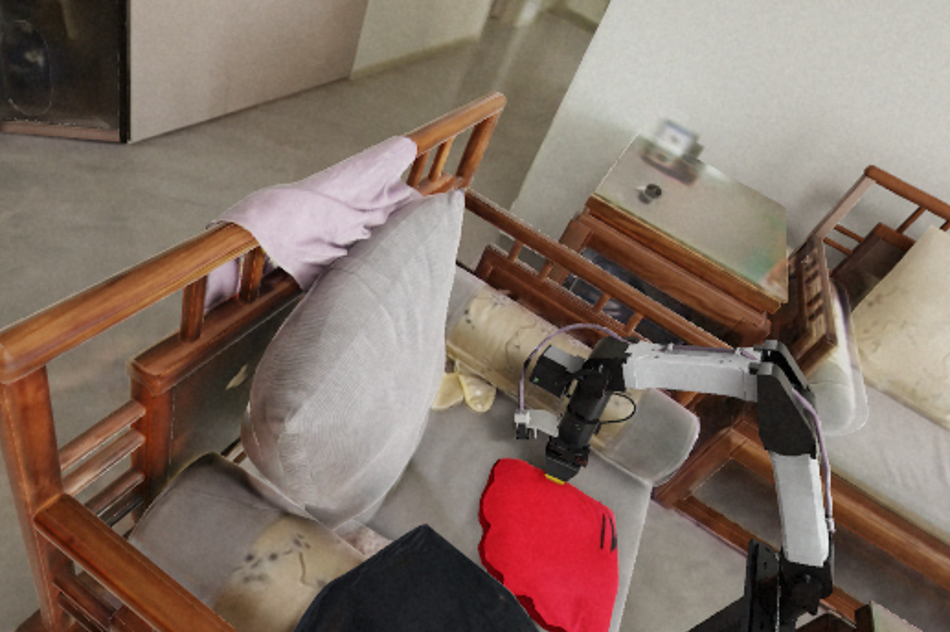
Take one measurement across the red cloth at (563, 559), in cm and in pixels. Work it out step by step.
Actual size ≈ 23.7 cm
Endpoints: (478, 517), (618, 587)
Apparent size = √((618 − 478)² + (587 − 517)²) = 157 px
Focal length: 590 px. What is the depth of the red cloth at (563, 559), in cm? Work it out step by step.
Depth = focal length × actual size / apparent size = 590 × 23.7 / 157 = 89.1 cm
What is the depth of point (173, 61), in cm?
198.2
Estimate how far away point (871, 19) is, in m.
1.61
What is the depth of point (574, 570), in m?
0.90
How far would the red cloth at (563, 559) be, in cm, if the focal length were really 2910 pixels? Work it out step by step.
Depth = focal length × actual size / apparent size = 2910 × 23.7 / 157 = 439.3 cm
